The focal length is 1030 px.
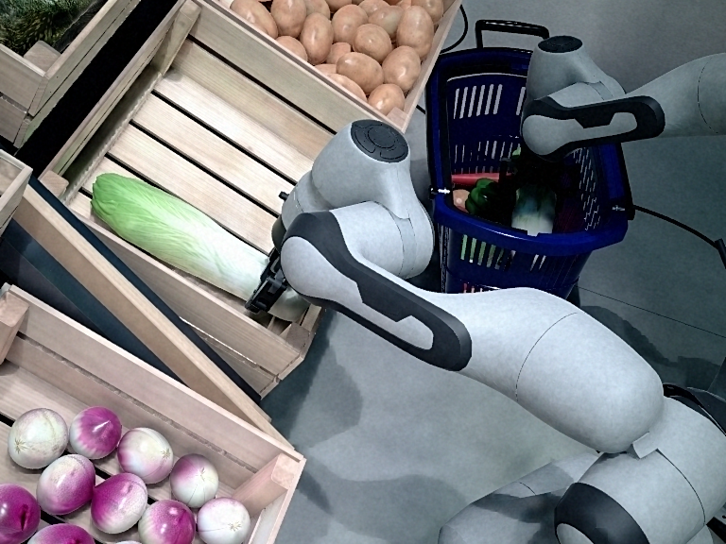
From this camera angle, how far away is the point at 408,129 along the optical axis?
89.94 inches

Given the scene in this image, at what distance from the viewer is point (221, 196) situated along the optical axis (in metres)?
1.466

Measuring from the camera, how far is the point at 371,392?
181.4 cm

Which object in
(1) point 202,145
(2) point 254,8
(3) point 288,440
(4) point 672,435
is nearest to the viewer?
(4) point 672,435

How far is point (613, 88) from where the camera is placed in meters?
1.579

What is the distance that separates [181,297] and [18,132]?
0.267 meters

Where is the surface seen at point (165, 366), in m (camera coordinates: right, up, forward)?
(-0.221, -0.106, 1.152)

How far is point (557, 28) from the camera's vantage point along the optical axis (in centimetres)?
257.7

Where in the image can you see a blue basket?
(561, 250)

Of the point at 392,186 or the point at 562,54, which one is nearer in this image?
the point at 392,186

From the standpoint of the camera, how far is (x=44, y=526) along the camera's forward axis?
1097mm

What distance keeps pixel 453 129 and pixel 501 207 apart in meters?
0.175

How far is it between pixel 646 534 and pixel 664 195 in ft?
4.612

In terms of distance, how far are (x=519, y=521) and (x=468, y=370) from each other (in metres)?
0.274

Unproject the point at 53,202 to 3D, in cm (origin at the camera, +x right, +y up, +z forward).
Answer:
(-33.8, 7.6, 112.3)

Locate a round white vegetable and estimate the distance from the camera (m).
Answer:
(40,433), 1.084 m

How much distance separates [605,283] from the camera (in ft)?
6.633

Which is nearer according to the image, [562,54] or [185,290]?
[185,290]

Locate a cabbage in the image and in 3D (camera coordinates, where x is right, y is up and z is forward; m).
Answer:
[177,234], at (-0.237, 0.048, 1.313)

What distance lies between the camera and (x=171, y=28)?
1.446m
